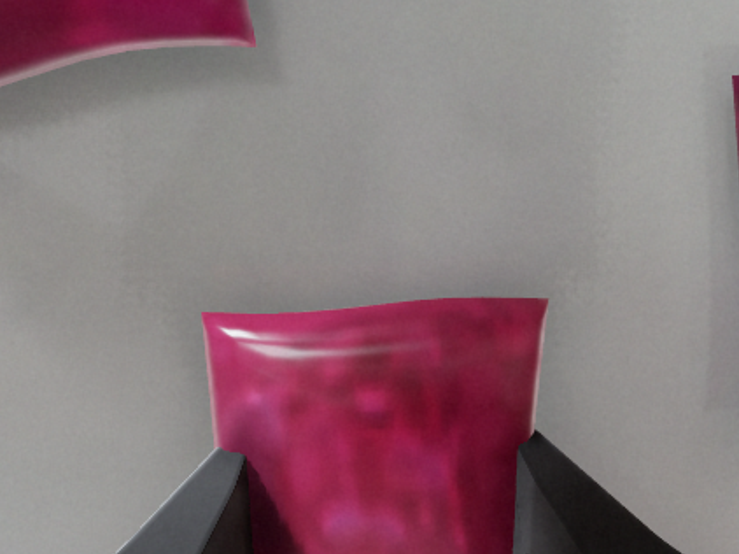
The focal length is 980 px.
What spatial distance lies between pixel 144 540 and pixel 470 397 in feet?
0.118

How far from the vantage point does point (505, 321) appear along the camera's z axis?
10.2cm

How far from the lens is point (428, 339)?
101 mm

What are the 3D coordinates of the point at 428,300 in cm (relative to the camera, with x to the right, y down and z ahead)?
(0.6, 0.2, 10.3)

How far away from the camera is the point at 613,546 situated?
81 millimetres

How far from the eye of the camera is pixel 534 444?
10.6 centimetres

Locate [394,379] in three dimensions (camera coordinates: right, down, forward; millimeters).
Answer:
(3, 10, 101)

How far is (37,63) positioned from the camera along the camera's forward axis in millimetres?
85

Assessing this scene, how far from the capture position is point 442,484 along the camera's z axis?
106mm

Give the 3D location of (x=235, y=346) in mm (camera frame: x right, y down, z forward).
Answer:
(-14, 7, 101)

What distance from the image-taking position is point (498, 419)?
0.104 metres

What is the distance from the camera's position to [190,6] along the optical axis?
0.266 ft

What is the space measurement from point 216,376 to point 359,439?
0.016 metres

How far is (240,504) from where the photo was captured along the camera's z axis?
0.328ft

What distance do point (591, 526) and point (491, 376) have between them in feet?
0.070

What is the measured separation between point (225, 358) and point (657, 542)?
45mm
